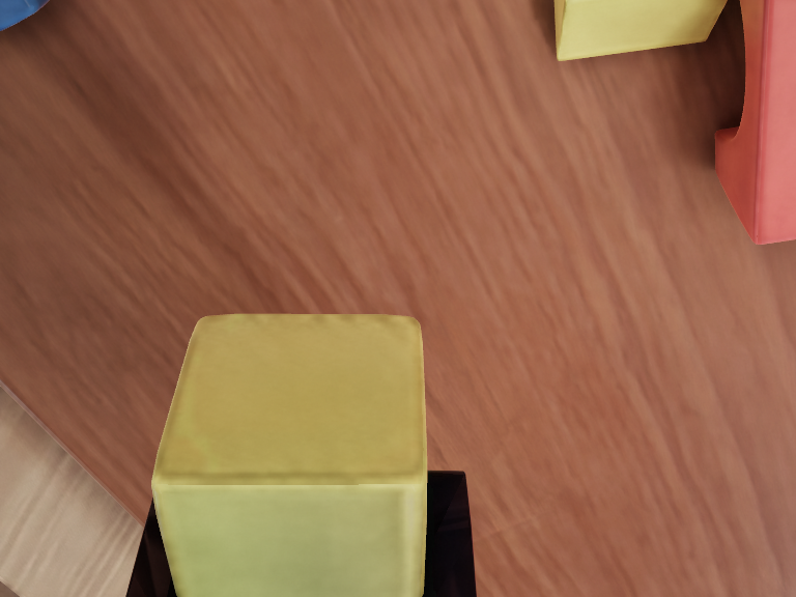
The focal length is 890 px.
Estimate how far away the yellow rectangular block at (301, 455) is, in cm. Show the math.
Physical size ≈ 2.9 cm
Edge pixels: (156, 455), (426, 455)
Apparent size = 426 − 156 = 270 px
Distance from the camera = focal length × physical size ÷ apparent size = 890 × 2.9 ÷ 270 = 9.6 cm
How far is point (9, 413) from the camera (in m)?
0.260
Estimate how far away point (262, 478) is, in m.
0.092
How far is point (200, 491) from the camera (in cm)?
9.2
